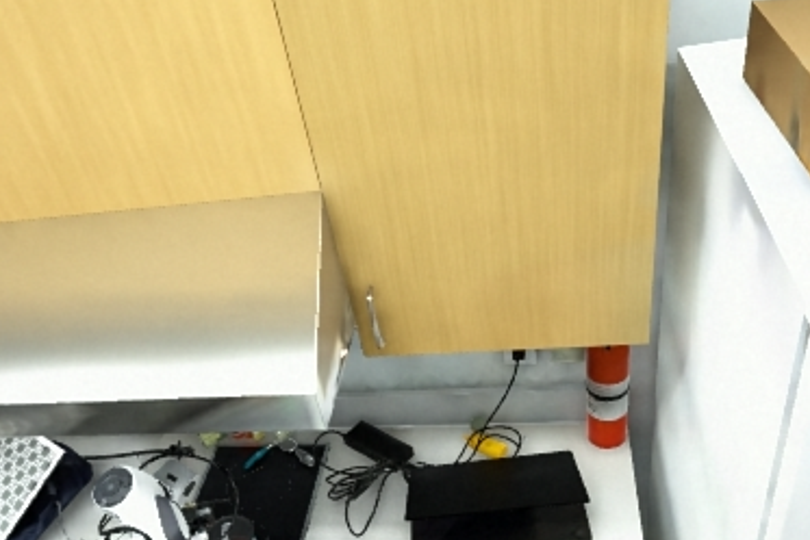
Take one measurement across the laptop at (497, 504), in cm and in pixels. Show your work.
Real size ≈ 35.8 cm
Edge pixels: (403, 514), (588, 495)
Size in the image = √((588 - 403)² + (514 - 495)²) = 186 px
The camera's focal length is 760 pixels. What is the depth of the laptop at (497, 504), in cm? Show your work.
Distance = focal length · real size / size in the image = 760 · 35.8 / 186 = 146.3 cm
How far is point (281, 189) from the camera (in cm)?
108.0
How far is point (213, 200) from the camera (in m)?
1.108
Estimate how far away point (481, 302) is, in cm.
115.8
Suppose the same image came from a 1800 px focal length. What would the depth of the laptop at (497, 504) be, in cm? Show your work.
Distance = focal length · real size / size in the image = 1800 · 35.8 / 186 = 346.5 cm
